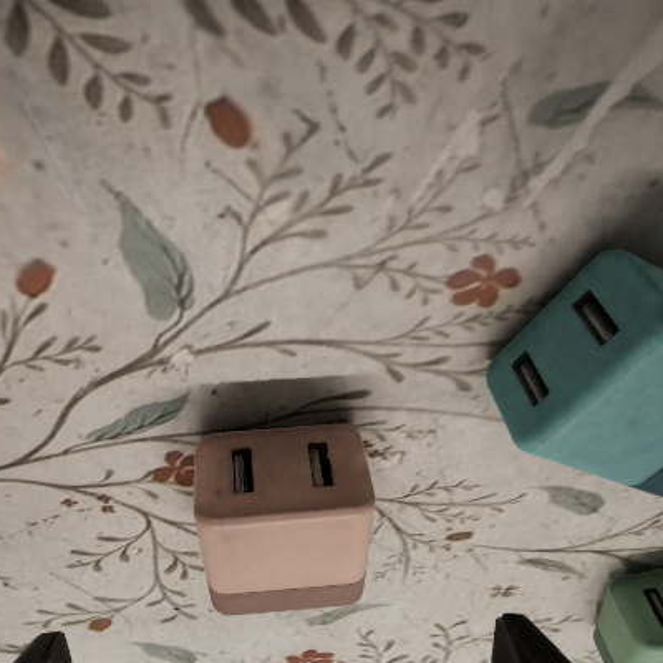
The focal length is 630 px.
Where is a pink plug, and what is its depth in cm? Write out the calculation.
Location: (279, 539)
Edge pixels: (195, 526), (374, 511)
Span in pixels = sqrt((374 - 195)^2 + (526 - 511)^2) = 180 px
Physical span ≈ 3.9 cm
Distance from the camera = focal length * physical span / span in pixels = 630 * 3.9 / 180 = 13.7 cm
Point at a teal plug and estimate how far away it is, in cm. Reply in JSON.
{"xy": [647, 355], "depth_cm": 11.0}
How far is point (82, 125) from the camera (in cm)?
10.4
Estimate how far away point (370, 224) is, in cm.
12.1
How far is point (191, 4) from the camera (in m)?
0.093
